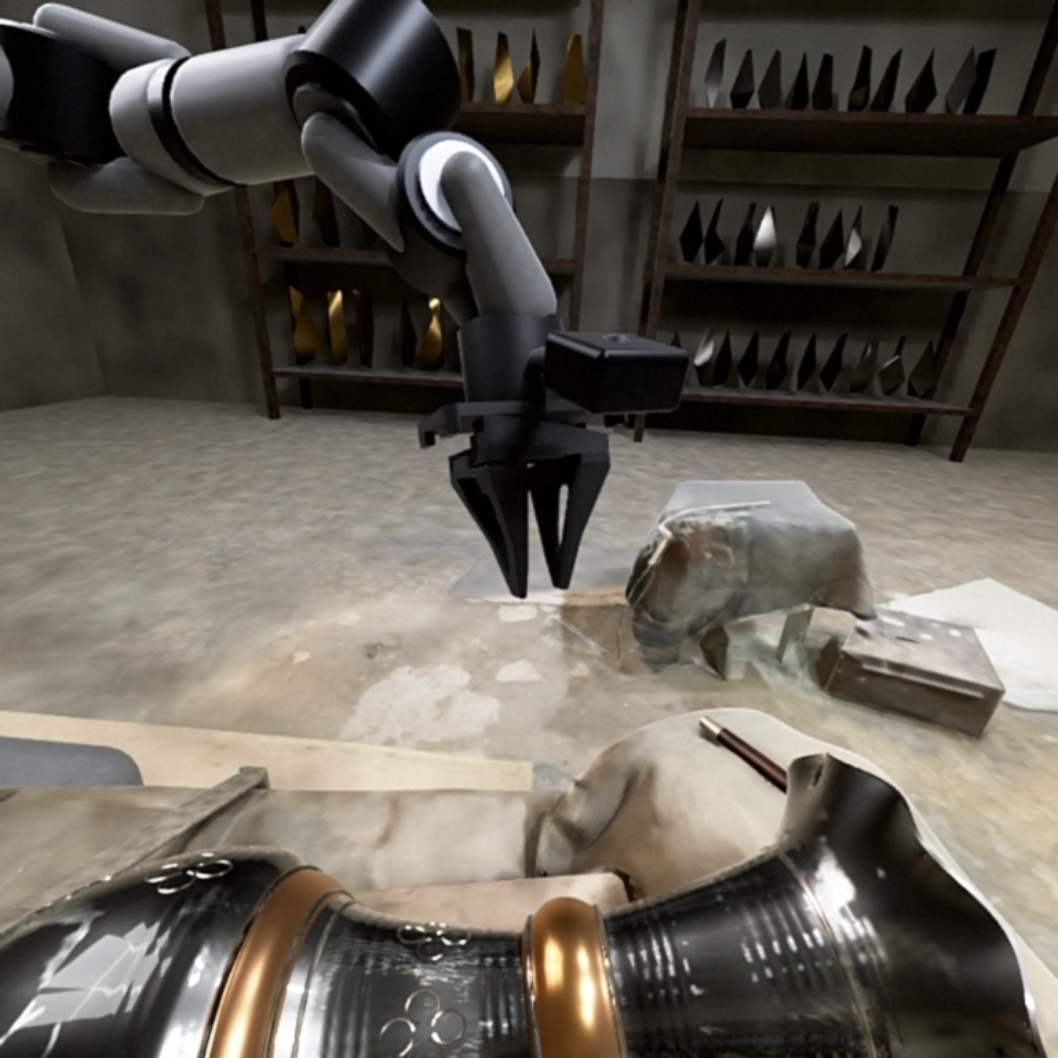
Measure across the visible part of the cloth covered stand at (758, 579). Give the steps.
Actual span ~ 34.5 cm
Edges: (628, 579), (870, 579)
Span in pixels = 870 - 628 = 242 px
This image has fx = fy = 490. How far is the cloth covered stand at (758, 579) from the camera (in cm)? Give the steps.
Distance = focal length * actual span / span in pixels = 490 * 34.5 / 242 = 69.9 cm
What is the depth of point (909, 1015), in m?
0.10
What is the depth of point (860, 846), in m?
0.12
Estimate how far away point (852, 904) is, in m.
0.12
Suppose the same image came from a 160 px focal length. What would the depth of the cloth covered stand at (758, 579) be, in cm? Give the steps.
Distance = focal length * actual span / span in pixels = 160 * 34.5 / 242 = 22.8 cm
